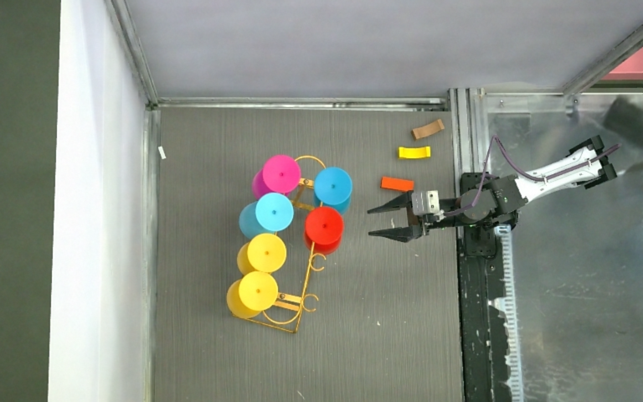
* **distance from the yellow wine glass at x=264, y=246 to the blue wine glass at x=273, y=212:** 0.2 ft
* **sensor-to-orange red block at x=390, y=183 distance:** 6.6 ft
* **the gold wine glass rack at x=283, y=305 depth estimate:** 6.2 ft
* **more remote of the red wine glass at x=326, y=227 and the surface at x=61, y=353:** the red wine glass at x=326, y=227
